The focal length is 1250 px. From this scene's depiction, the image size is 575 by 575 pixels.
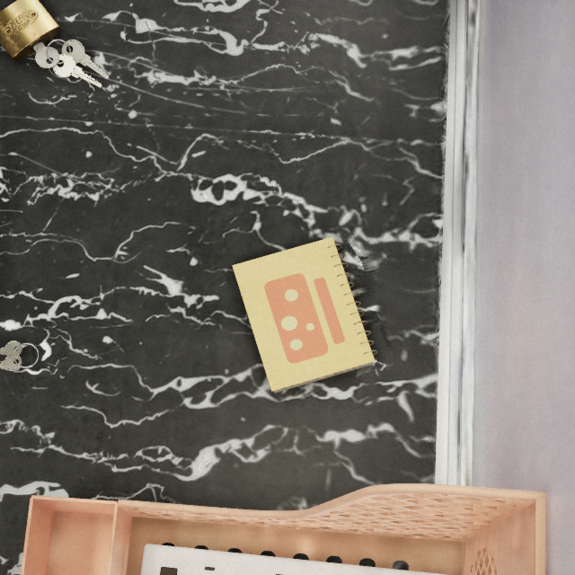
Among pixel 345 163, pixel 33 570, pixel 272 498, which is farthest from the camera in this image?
pixel 345 163

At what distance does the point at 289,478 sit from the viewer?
3.057 feet

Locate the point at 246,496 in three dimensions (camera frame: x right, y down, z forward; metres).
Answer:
(-0.030, 0.156, 0.929)

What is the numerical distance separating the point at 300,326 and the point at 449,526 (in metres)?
0.219

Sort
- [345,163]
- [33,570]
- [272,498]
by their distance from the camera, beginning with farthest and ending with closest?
[345,163] → [272,498] → [33,570]

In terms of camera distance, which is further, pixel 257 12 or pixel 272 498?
pixel 257 12

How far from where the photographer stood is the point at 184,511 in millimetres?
838

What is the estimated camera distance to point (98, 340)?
964 mm

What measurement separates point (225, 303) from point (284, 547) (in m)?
0.193

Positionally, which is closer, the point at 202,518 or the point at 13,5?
the point at 202,518

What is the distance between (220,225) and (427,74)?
0.212 meters

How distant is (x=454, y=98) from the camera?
3.378 ft

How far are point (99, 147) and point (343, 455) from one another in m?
0.317

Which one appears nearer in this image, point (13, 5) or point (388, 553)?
point (388, 553)

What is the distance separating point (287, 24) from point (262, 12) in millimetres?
24

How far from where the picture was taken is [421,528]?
82.9 centimetres

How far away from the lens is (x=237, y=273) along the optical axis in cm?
96.5

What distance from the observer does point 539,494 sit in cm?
64.3

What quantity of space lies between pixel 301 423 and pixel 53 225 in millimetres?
253

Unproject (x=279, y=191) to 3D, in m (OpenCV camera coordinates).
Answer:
(-0.006, -0.076, 0.995)

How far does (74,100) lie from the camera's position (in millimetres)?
1020

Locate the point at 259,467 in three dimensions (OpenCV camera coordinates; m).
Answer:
(-0.021, 0.135, 0.934)

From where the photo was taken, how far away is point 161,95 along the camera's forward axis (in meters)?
1.020
